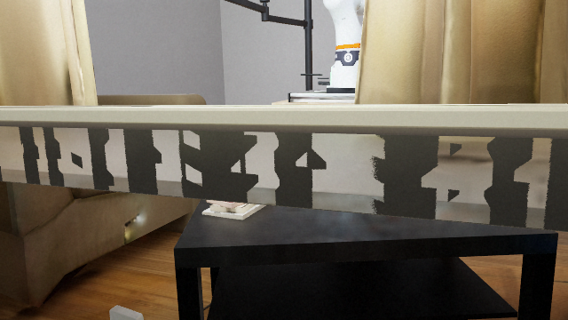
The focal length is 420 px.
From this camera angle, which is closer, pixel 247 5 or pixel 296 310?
pixel 296 310

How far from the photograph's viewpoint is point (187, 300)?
989 millimetres

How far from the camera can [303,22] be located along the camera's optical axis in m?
2.027

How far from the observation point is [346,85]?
1619 mm

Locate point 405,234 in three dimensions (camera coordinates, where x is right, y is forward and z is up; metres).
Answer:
(0.291, 1.013, -0.178)

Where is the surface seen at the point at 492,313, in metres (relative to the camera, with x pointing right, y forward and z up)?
(0.533, 1.082, -0.392)

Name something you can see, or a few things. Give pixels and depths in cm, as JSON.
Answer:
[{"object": "white book", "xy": [208, 212], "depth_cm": 119.3}]

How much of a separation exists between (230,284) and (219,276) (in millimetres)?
68

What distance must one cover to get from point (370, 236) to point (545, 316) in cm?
47.8

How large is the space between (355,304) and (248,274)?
1.197 feet

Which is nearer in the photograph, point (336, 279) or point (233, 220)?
point (233, 220)

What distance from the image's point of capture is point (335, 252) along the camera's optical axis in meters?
0.980

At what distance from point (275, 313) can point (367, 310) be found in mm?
243

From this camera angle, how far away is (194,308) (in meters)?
0.993

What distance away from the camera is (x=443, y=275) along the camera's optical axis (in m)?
1.295

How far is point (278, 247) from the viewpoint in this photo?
3.191ft

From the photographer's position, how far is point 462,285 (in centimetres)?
122.7

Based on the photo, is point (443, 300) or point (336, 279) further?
point (336, 279)
